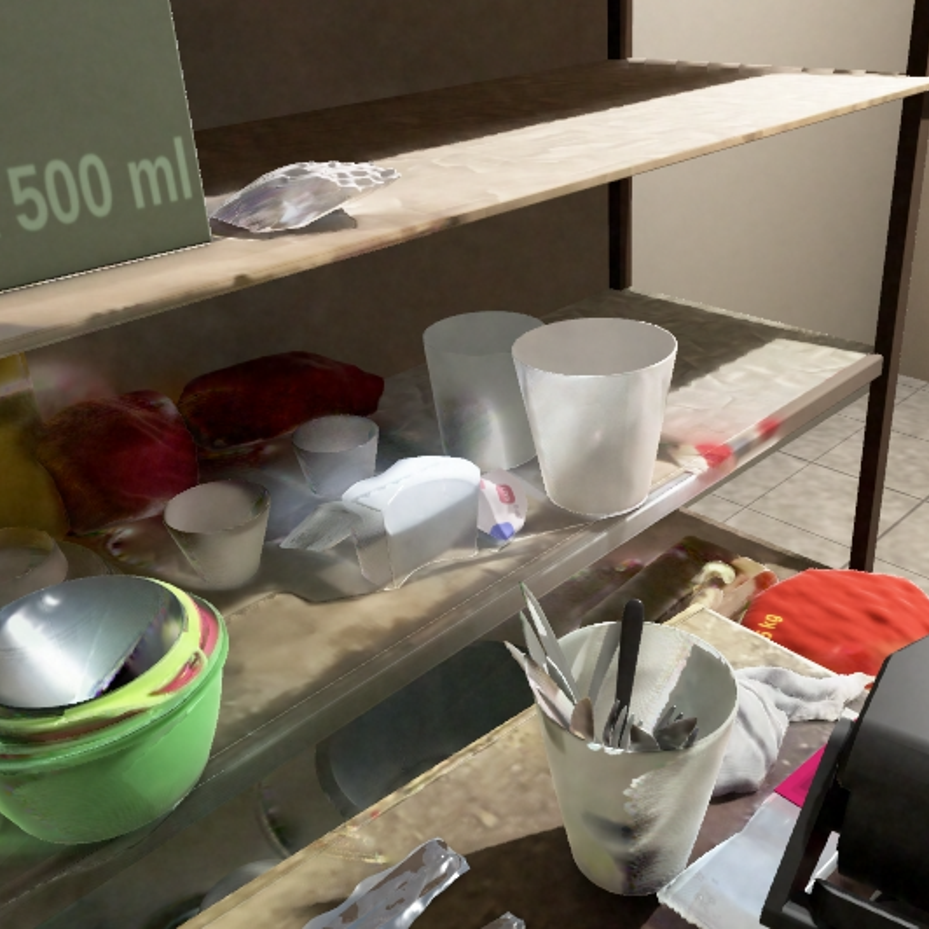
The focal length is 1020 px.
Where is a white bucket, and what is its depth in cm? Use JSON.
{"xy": [582, 451], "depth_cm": 115.6}
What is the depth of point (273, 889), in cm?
59.2
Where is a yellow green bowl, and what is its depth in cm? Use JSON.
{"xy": [154, 683], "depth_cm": 76.1}
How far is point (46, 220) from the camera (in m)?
0.710
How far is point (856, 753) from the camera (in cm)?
29.7
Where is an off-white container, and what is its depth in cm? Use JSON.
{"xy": [217, 517], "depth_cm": 115.6}
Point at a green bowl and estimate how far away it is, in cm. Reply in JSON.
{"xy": [178, 739], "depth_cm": 78.4}
